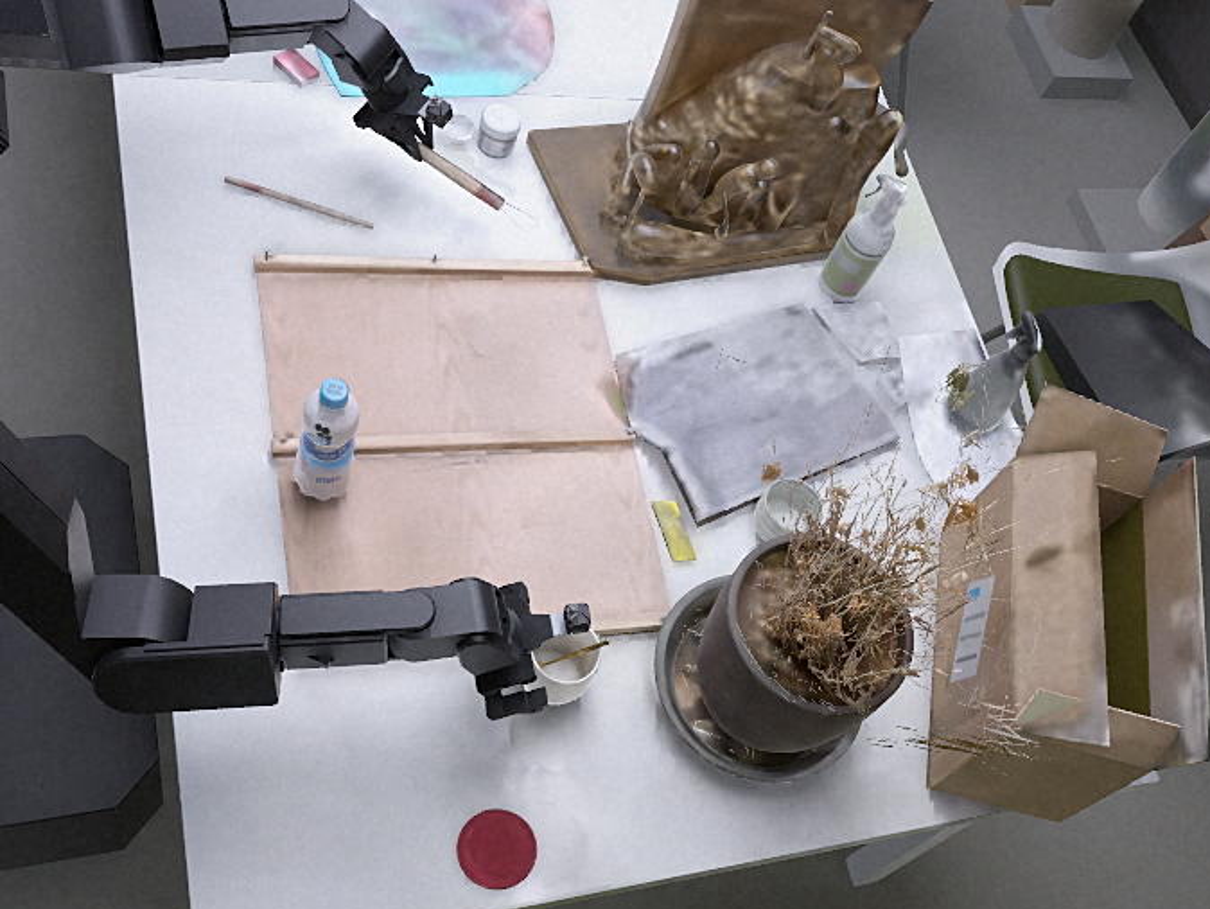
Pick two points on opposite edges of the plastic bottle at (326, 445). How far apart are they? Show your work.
True size ≈ 6.0 cm
Opposite edges: (299, 442), (353, 449)
Size in the image = √((353 - 299)² + (449 - 442)²) = 54 px
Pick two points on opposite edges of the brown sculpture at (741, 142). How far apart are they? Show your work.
True size ≈ 56.9 cm
Opposite edges: (526, 142), (906, 142)
Size in the image = 906 - 526 = 380 px
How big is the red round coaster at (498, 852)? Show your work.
True size ≈ 9.0 cm
Opposite edges: (468, 820), (526, 878)
Size in the image = √((526 - 468)² + (878 - 820)²) = 82 px
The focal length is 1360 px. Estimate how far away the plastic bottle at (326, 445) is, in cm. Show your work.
Depth = focal length · true size / size in the image = 1360 · 6.0 / 54 = 151.1 cm
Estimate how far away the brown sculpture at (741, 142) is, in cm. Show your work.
Depth = focal length · true size / size in the image = 1360 · 56.9 / 380 = 203.6 cm
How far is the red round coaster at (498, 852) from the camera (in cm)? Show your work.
Depth = focal length · true size / size in the image = 1360 · 9.0 / 82 = 149.3 cm
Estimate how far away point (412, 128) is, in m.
1.794
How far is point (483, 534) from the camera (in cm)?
169.0
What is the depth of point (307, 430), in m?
1.521
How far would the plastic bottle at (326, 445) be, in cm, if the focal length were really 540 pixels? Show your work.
Depth = focal length · true size / size in the image = 540 · 6.0 / 54 = 60.0 cm
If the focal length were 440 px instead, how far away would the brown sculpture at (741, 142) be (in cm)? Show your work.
Depth = focal length · true size / size in the image = 440 · 56.9 / 380 = 65.9 cm
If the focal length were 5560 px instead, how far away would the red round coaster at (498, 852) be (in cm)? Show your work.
Depth = focal length · true size / size in the image = 5560 · 9.0 / 82 = 610.2 cm
